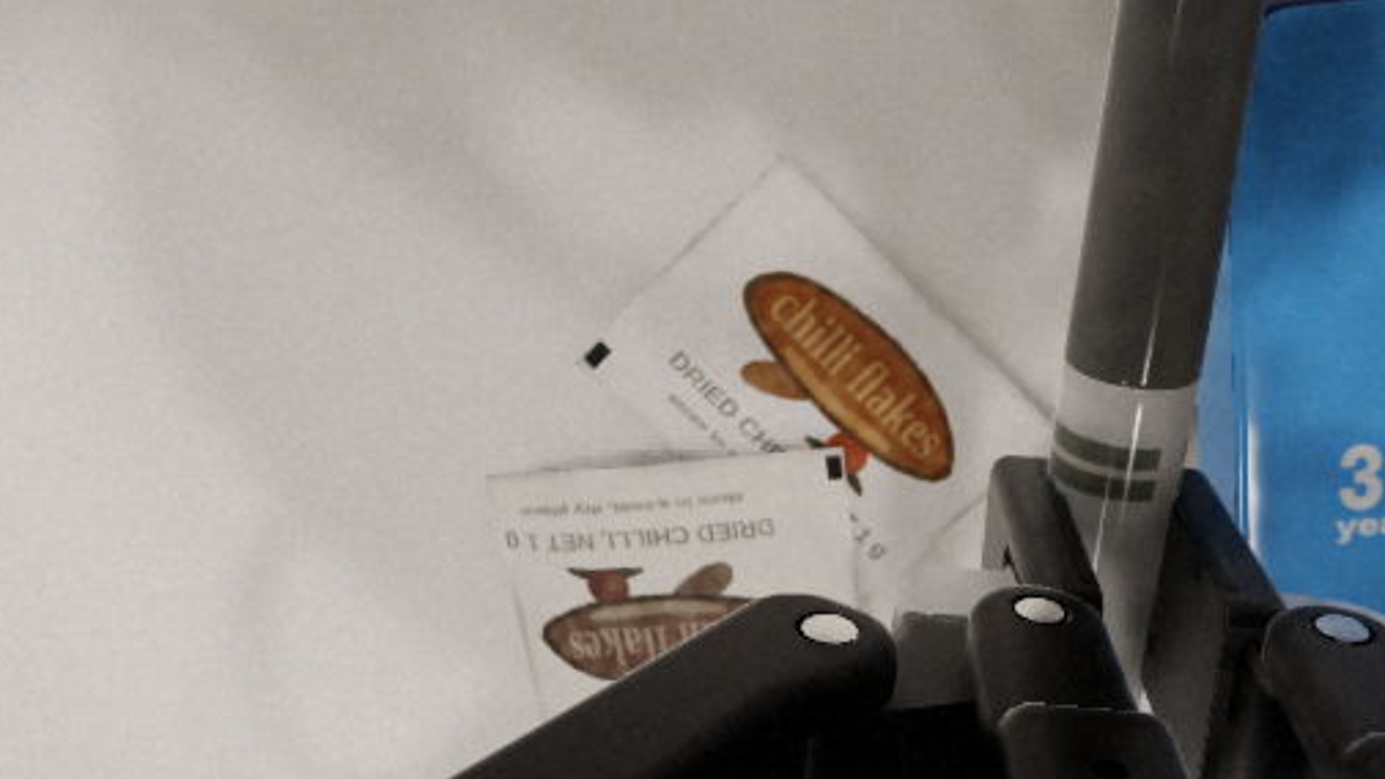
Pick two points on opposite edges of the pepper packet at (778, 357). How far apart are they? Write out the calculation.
Actual size ≈ 6.3 cm
Edge pixels: (676, 255), (948, 527)
Size in the image = sqrt((948 - 676)^2 + (527 - 255)^2) = 385 px
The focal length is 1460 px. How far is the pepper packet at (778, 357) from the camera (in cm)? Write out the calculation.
Depth = focal length * actual size / size in the image = 1460 * 6.3 / 385 = 23.9 cm
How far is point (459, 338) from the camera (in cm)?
23.0
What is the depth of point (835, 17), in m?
0.215
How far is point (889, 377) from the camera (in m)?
0.229
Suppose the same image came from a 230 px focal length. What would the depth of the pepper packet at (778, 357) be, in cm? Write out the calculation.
Depth = focal length * actual size / size in the image = 230 * 6.3 / 385 = 3.8 cm
